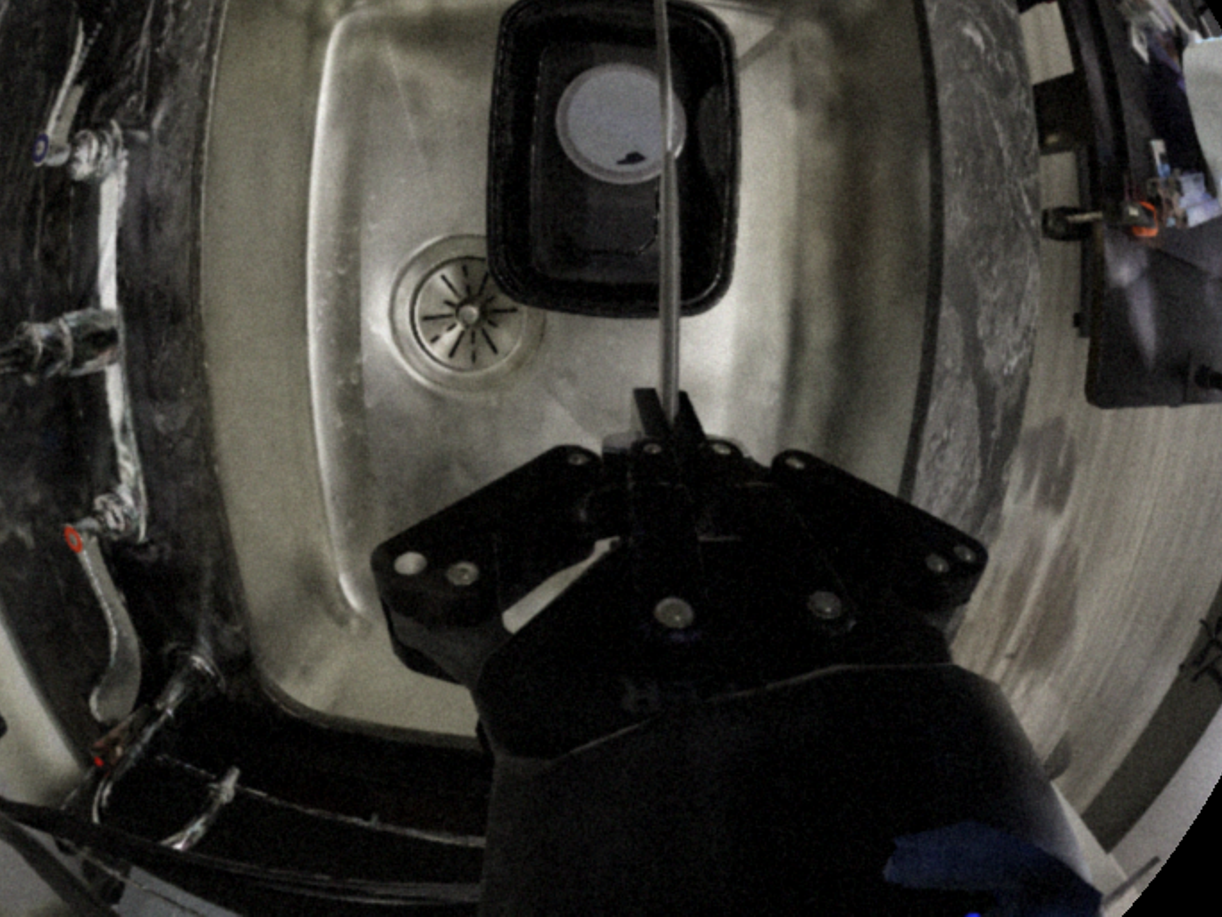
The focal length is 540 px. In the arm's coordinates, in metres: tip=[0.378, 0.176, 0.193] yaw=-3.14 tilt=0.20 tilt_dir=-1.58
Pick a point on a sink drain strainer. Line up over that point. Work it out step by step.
Sink drain strainer: at (470, 313)
Spot straight below the gripper: (608, 342)
Offset right in the picture ≈ -0.101 m
Offset up in the picture ≈ 0.017 m
Picture right, in the arm's axes = (cos(yaw), sin(yaw)) = (cos(-3.14), sin(-3.14)) = (-1.000, -0.002)
Picture up, in the arm's axes = (-sin(yaw), cos(yaw)) = (0.002, -1.000)
Move = offset right * picture right + offset up * picture up = -0.101 * (-1.000, -0.002) + 0.017 * (0.002, -1.000) = (0.101, -0.017) m
Goal = tip + move = (0.378, 0.176) + (0.101, -0.017) = (0.479, 0.159) m
Distance to move = sqrt(0.101^2 + (-0.017)^2) = 0.102 m
Already lined up (within 0.02 m)? 0.102 >= 0.02, so no
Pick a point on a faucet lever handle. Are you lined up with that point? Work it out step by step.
Faucet lever handle: at (92, 13)
Spot straight below the gripper: (608, 342)
Offset right in the picture ≈ -0.250 m
Offset up in the picture ≈ 0.182 m
Picture right, in the arm's axes = (cos(yaw), sin(yaw)) = (cos(-3.14), sin(-3.14)) = (-1.000, -0.002)
Picture up, in the arm's axes = (-sin(yaw), cos(yaw)) = (0.002, -1.000)
Move = offset right * picture right + offset up * picture up = -0.250 * (-1.000, -0.002) + 0.182 * (0.002, -1.000) = (0.250, -0.181) m
Goal = tip + move = (0.378, 0.176) + (0.250, -0.181) = (0.628, -0.005) m
Distance to move = sqrt(0.250^2 + (-0.181)^2) = 0.309 m
Lined up (within 0.02 m)? 0.309 >= 0.02, so no
